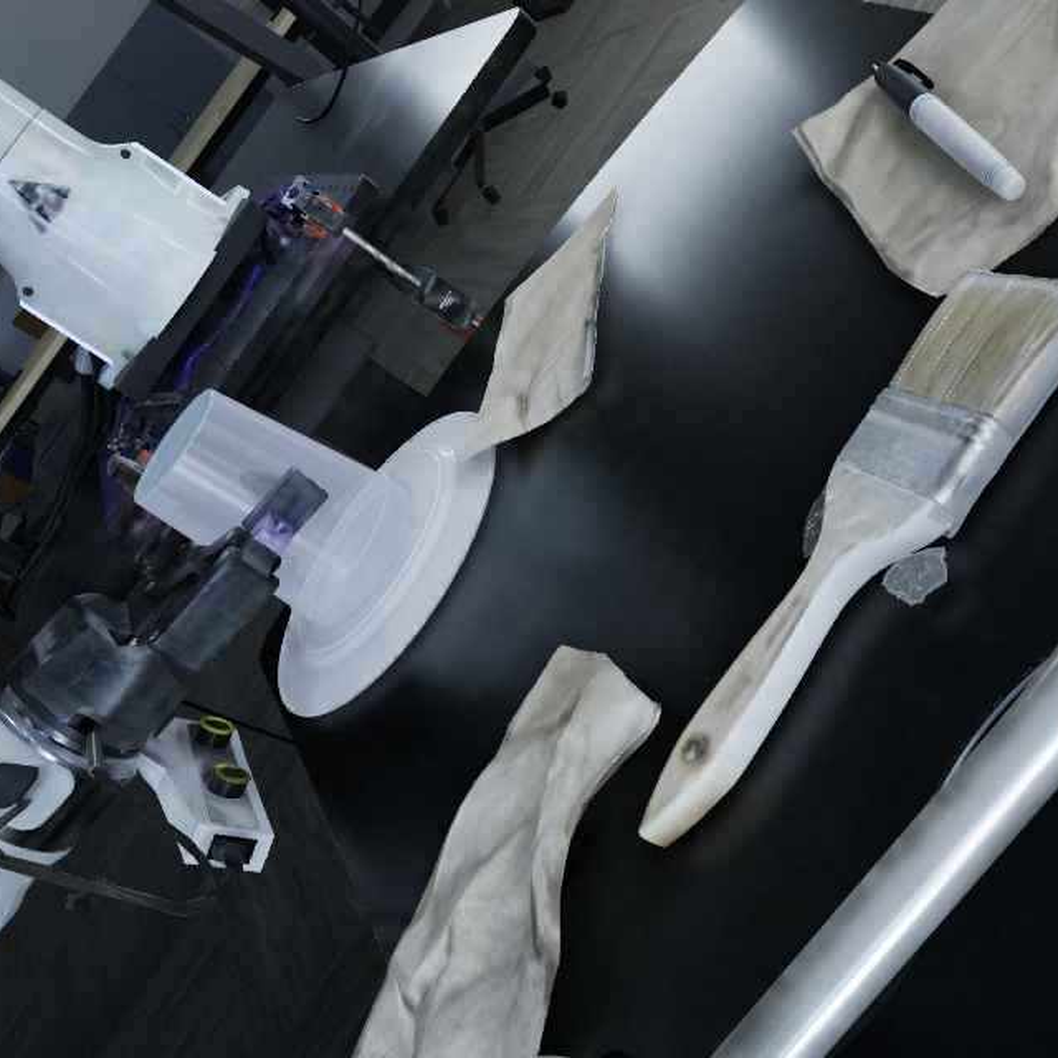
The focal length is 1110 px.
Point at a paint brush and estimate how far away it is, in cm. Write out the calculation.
Position in the image: (994, 341)
Edges: (727, 793), (1036, 277)
Size in the image = sqrt((1036 - 727)^2 + (793 - 277)^2) = 601 px
True size ≈ 18.0 cm
Depth = focal length * true size / size in the image = 1110 * 18.0 / 601 = 33.2 cm
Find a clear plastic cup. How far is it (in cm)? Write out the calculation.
Position in the image: (200, 498)
Edges: (170, 428), (385, 571)
Size in the image = sqrt((385 - 170)^2 + (571 - 428)^2) = 258 px
True size ≈ 13.2 cm
Depth = focal length * true size / size in the image = 1110 * 13.2 / 258 = 56.8 cm
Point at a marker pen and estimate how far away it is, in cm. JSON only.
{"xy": [989, 171], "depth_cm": 37.3}
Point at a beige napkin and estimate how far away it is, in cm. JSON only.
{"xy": [485, 999], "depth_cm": 35.4}
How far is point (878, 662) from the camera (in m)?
0.314
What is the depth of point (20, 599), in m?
0.959
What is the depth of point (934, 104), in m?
0.417
